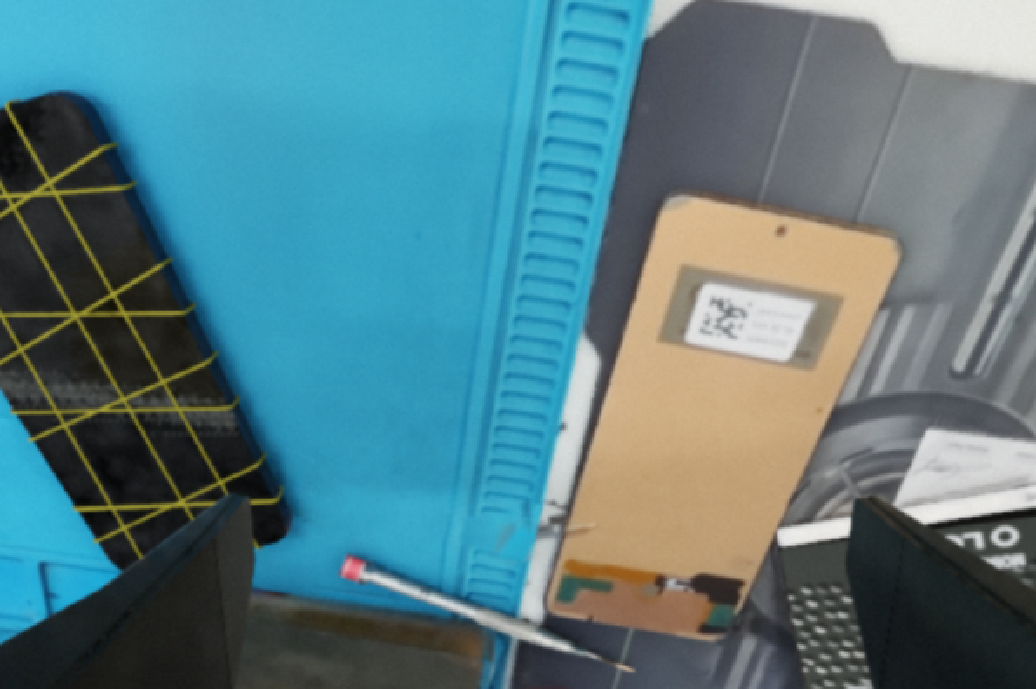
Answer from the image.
How far would I have to move to get from the tan phone screen panel near (713, 300) to the black smartphone near (105, 383) in a straight line?
Options: 95mm | 204mm
-> 204mm
The tan phone screen panel near (713, 300) — how wide is it in reality?
Options: 41mm | 147mm | 78mm | 22mm
-> 78mm
What is the distance between the camera and the tan phone screen panel near (713, 300)?
Options: 502mm | 59mm | 246mm | 121mm
-> 246mm
